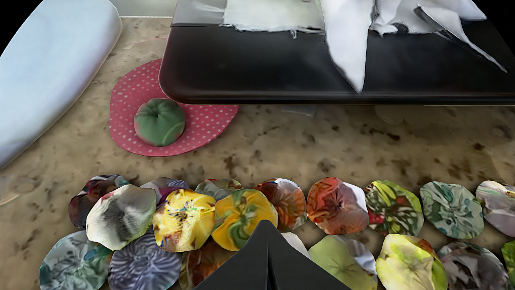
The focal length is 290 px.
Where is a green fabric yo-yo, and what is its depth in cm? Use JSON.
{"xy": [159, 127], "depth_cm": 19.2}
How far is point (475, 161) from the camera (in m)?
0.196
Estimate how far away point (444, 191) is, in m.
0.175
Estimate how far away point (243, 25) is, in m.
0.166
